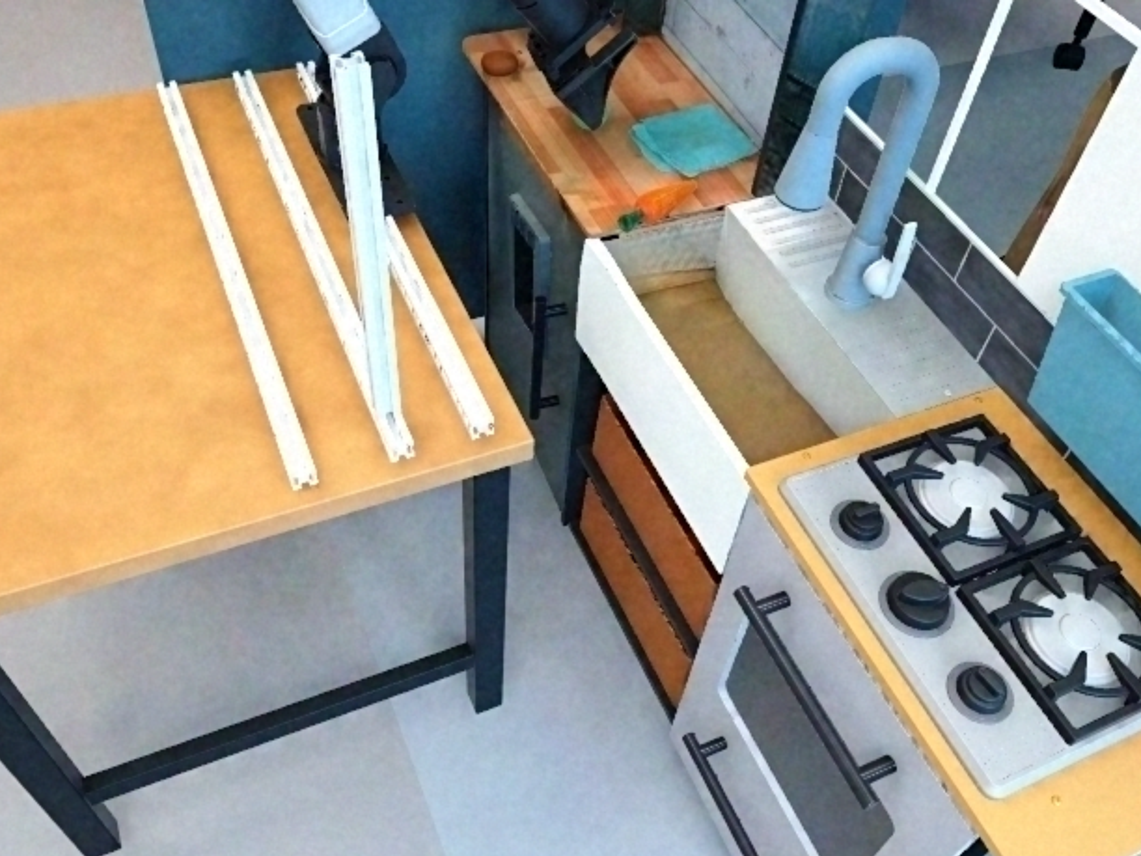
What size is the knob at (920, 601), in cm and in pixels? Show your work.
Physical size: about 4.8 cm
Edge pixels: (887, 601), (950, 601)
Size in the image = 950 - 887 = 63 px
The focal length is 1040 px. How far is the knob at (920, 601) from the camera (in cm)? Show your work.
Depth = focal length * physical size / size in the image = 1040 * 4.8 / 63 = 79.2 cm
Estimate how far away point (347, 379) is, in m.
0.91
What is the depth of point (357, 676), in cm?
129.9
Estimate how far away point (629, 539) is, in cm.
124.6
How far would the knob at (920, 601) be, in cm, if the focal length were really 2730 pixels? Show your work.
Depth = focal length * physical size / size in the image = 2730 * 4.8 / 63 = 208.0 cm
